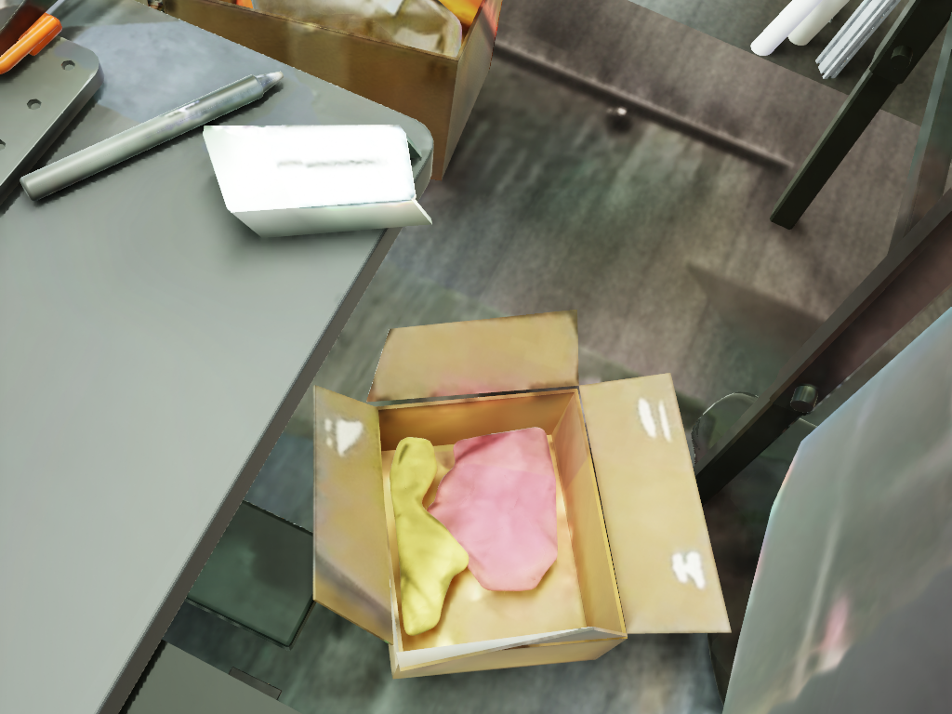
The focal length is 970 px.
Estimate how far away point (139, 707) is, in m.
0.35
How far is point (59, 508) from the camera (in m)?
0.36
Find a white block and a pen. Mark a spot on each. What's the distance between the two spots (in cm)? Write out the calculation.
White block: pixel (336, 185), depth ~ 40.2 cm
Pen: pixel (84, 159), depth ~ 41.2 cm
Difference across the image ~ 10.9 cm
Depth difference = 41.2 - 40.2 = 1.0 cm
Straight-line distance = sqrt(difference across the image**2 + depth difference**2) = sqrt(10.9**2 + 1.0**2) = 10.9 cm
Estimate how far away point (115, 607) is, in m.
0.34
